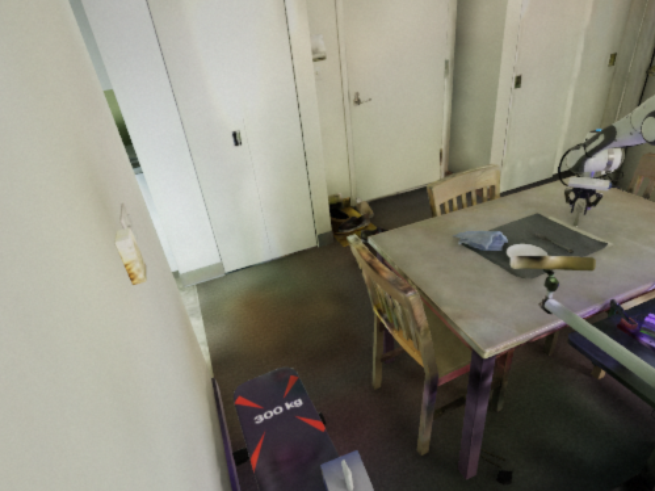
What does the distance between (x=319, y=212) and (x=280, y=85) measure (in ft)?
3.12

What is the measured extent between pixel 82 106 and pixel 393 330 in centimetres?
123.8

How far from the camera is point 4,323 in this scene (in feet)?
1.16

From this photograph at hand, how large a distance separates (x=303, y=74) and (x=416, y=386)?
197.3 cm

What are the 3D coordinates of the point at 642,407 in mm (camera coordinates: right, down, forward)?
(1385, 713, 1752)

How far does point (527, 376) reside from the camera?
1.95m

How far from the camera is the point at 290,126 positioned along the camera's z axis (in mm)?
2659

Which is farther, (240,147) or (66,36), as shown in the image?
(240,147)

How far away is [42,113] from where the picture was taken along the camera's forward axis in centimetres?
63.1

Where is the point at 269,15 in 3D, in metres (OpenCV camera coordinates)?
(-0.337, -1.345, 2.316)

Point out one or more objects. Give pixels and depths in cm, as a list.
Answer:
- dark placemat (516,235): 164.1 cm
- blue cloth napkin (491,238): 157.2 cm
- wooden chair (445,189): 188.4 cm

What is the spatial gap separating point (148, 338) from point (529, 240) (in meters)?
1.42

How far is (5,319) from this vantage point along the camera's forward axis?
358 mm

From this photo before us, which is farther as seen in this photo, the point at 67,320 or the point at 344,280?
the point at 344,280

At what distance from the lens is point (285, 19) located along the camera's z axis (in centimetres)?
235.6

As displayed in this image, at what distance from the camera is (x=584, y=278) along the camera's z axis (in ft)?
4.50

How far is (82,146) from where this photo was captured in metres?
0.81

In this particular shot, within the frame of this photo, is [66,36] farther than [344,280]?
No
